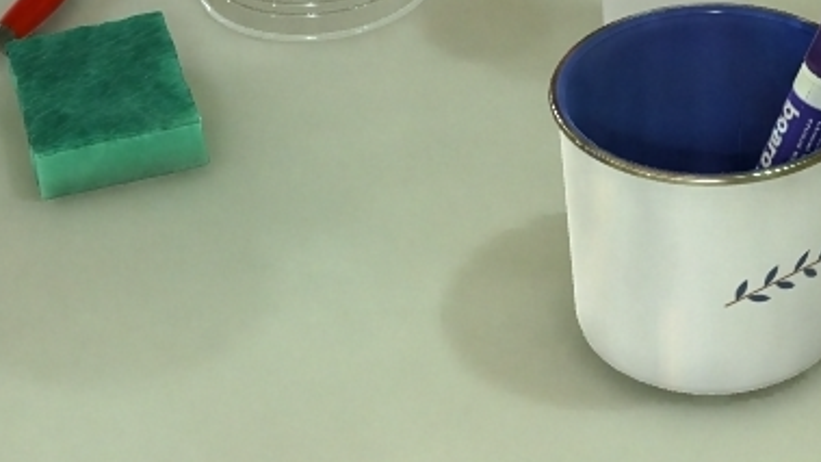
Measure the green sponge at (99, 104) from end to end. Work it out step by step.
Actual span ~ 5.8 cm
Endpoints: (24, 121), (188, 86)
Span in pixels = sqrt((188 - 24)**2 + (121 - 86)**2) = 168 px
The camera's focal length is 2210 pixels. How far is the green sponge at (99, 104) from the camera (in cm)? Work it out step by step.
Depth = focal length * actual span / span in pixels = 2210 * 5.8 / 168 = 76.3 cm
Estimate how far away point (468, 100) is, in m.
0.815
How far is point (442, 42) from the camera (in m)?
0.847
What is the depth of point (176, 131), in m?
0.775
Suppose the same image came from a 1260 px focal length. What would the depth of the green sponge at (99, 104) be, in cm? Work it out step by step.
Depth = focal length * actual span / span in pixels = 1260 * 5.8 / 168 = 43.5 cm
